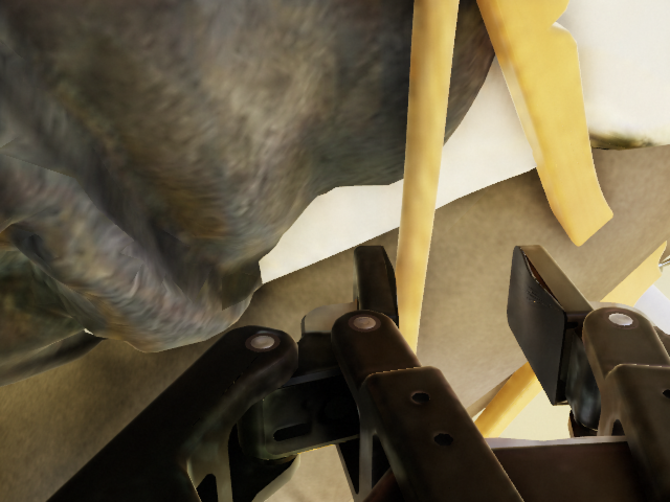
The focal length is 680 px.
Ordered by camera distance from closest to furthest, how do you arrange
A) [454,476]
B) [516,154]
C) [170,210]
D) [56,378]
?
[454,476], [170,210], [516,154], [56,378]

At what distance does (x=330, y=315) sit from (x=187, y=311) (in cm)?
9.6

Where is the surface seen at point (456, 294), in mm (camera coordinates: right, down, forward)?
(48, 17, 270)

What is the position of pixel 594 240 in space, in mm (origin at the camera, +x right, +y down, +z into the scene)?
(102, -4, 268)

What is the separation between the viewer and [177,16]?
5.74 inches

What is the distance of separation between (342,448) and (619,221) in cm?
18.5

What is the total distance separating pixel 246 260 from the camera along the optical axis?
253 millimetres

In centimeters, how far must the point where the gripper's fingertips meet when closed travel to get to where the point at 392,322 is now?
5.1

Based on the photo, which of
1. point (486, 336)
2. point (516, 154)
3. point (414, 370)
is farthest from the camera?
point (486, 336)

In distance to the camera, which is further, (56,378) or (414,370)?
(56,378)

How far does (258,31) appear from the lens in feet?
0.527

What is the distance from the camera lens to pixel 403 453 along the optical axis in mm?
85

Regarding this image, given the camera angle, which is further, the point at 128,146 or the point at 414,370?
the point at 128,146

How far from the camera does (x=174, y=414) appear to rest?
0.323 ft

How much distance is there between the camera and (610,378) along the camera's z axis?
105 millimetres

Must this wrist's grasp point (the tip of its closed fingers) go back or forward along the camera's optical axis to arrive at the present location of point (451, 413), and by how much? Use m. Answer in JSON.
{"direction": "back", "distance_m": 0.079}

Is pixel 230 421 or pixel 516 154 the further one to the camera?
pixel 516 154

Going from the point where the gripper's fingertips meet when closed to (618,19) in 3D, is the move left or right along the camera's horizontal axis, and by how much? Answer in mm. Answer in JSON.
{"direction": "right", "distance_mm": 52}

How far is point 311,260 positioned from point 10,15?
0.476 ft

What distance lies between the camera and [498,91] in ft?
0.673

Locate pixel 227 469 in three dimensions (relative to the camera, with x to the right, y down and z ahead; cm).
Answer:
(-1.6, 3.3, 10.4)

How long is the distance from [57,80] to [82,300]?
0.247ft

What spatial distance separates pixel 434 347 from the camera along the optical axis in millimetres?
281

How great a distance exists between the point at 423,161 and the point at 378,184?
0.046 metres

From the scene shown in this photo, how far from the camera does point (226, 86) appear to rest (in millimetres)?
160

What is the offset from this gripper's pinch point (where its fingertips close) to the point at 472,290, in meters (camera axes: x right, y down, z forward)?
(0.027, 0.008, 0.099)

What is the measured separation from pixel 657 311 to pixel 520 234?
0.232 metres
